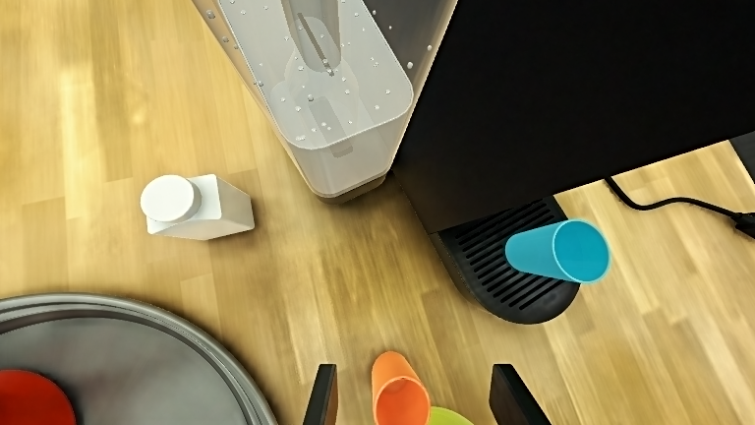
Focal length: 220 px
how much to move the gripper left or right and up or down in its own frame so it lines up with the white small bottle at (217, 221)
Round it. The alignment correction needed for the white small bottle at (217, 221) in the gripper frame is 13 cm to the left and 5 cm up.
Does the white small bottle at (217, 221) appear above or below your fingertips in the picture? The white small bottle at (217, 221) appears above the fingertips in the picture.
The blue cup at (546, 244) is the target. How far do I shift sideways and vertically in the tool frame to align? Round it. To line the gripper up with the blue cup at (546, 244) in its own frame, it should move 10 cm to the right and 4 cm up.
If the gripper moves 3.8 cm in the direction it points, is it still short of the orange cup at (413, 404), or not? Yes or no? Yes
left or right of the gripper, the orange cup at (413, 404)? Confirmed: right.
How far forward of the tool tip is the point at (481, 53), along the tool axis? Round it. Estimated 1 cm.
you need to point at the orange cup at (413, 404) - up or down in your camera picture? Should be down.
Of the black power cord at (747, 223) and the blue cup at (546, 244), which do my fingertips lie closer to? The blue cup.
